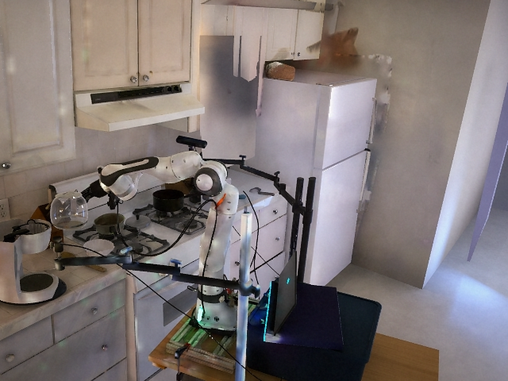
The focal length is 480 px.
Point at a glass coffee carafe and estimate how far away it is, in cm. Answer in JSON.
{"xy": [67, 209], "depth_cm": 197.1}
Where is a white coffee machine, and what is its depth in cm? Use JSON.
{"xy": [20, 292], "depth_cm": 189.1}
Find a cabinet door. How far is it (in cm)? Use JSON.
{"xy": [98, 23], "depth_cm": 214.5}
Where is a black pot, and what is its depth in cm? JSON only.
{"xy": [174, 200], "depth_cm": 279.6}
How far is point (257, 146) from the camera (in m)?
3.509
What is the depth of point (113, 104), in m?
2.307
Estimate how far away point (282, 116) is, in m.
3.320
